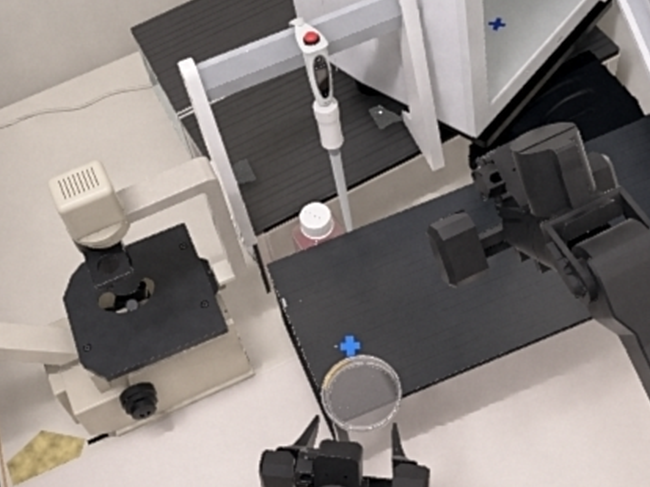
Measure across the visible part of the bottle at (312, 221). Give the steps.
Actual size: about 4.9 cm
Edge pixels: (306, 206), (320, 241)
Apparent size = sqrt((320 - 306)^2 + (241 - 206)^2) = 38 px
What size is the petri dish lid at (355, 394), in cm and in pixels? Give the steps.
Actual size: about 9.2 cm
Edge pixels: (322, 394), (401, 394)
Apparent size = 401 - 322 = 79 px
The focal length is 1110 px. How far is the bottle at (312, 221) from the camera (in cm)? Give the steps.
Depth = focal length * actual size / apparent size = 1110 * 4.9 / 38 = 143.1 cm
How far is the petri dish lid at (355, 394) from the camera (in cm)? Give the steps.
Depth = focal length * actual size / apparent size = 1110 * 9.2 / 79 = 129.3 cm
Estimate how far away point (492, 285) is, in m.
1.37
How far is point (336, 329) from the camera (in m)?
1.36
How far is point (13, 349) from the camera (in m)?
1.33
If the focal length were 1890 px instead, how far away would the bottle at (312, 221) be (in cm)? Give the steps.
Depth = focal length * actual size / apparent size = 1890 * 4.9 / 38 = 243.7 cm
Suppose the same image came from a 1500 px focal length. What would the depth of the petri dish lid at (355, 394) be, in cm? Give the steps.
Depth = focal length * actual size / apparent size = 1500 * 9.2 / 79 = 174.7 cm
